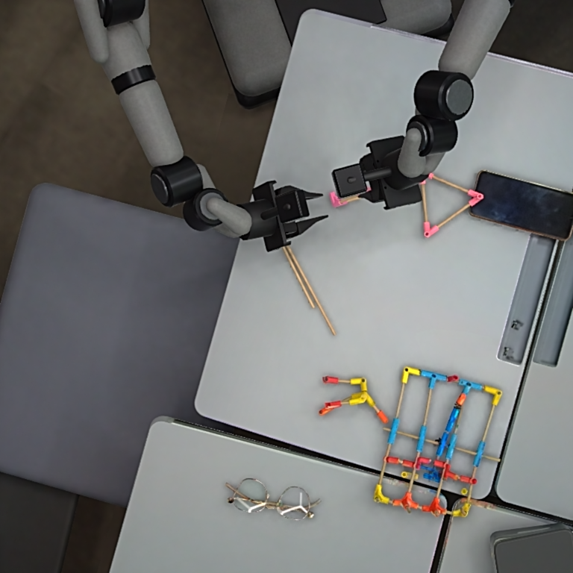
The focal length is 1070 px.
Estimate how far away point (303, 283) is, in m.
1.740
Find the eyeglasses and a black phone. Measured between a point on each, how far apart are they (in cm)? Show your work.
Eyeglasses: at (254, 501), depth ≈ 172.6 cm
Black phone: at (531, 201), depth ≈ 171.1 cm
Offset across the image ≈ 65.4 cm
Depth offset = 172.6 − 171.1 = 1.5 cm
Straight-line distance = √(offset across the image² + depth offset²) = √(65.4² + 1.5²) = 65.4 cm
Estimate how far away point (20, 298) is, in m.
1.965
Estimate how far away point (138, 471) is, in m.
1.757
